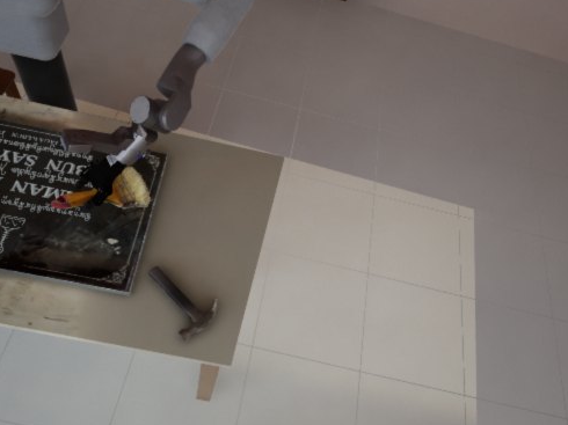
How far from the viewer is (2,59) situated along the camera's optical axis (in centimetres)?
233.3

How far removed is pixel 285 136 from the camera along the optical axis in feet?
7.92

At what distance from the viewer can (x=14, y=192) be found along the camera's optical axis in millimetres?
1161

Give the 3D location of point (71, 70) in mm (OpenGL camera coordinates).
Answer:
(-1067, 715, -2379)

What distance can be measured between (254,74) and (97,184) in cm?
170.5

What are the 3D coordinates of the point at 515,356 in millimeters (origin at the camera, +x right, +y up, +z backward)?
(979, -609, -2019)

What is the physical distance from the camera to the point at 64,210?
1162 millimetres

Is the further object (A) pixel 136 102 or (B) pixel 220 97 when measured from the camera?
(B) pixel 220 97

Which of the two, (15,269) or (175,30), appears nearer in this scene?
(15,269)

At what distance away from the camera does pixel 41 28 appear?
3.825ft

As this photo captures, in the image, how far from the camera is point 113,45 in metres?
2.52

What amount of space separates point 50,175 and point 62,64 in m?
0.36

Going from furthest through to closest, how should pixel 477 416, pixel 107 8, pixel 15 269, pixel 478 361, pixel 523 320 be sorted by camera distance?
pixel 107 8 > pixel 523 320 > pixel 478 361 > pixel 477 416 > pixel 15 269

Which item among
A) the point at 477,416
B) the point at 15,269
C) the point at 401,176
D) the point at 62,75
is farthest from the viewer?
the point at 401,176

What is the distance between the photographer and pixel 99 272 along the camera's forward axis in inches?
43.19

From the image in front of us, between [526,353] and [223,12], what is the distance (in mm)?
1857

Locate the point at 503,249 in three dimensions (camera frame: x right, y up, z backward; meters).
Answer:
(1.053, -0.178, -2.298)

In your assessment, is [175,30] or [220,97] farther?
[175,30]

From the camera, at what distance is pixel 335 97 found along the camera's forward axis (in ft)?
8.60

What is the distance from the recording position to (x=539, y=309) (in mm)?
2161

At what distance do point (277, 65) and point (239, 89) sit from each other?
11.91 inches

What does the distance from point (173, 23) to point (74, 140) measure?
200.3 cm

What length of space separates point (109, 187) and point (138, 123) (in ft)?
0.61
